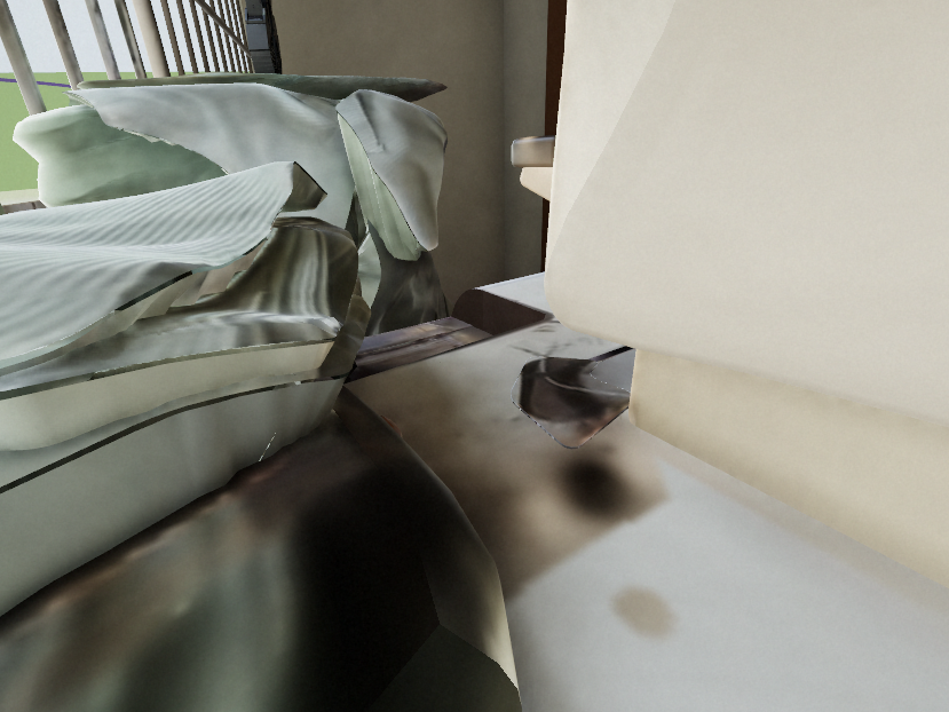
The span of the garment located at (386, 163) from edge to edge is 6.9 cm.
The garment located at (386, 163) has a depth from the camera of 29.5 cm.
